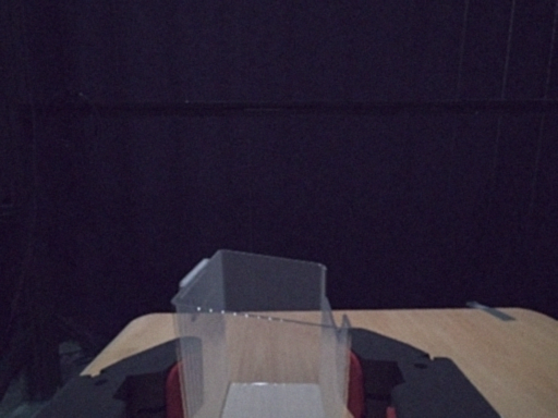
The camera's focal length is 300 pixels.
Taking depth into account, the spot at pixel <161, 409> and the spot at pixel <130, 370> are 1.0 in apart.
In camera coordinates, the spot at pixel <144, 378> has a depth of 6.0 in.
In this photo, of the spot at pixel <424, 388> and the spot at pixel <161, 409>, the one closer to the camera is the spot at pixel <424, 388>.
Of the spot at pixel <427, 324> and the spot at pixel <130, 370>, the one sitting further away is the spot at pixel <427, 324>.
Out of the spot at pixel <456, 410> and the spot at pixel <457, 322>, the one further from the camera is the spot at pixel <457, 322>.
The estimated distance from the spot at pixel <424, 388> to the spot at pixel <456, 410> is 0.6 in.
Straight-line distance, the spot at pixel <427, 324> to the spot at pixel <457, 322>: 1.7 in.
